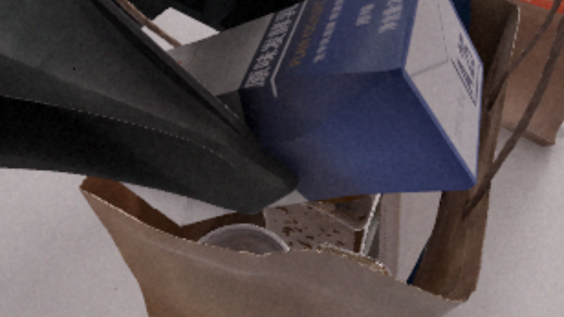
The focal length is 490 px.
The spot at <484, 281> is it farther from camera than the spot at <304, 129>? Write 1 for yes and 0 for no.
1
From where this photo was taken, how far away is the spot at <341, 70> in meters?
Around 0.095 m
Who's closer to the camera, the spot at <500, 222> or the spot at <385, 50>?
The spot at <385, 50>
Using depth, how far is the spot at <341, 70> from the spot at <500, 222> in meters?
Around 0.432 m
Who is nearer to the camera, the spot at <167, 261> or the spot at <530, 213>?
The spot at <167, 261>
